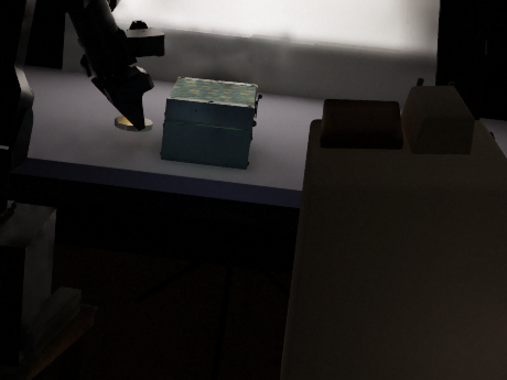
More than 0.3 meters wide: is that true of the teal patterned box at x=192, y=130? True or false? false
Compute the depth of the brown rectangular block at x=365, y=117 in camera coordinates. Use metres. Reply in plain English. The depth is 0.843 meters.
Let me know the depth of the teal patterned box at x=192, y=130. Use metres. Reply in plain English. I'd estimate 1.480 meters.
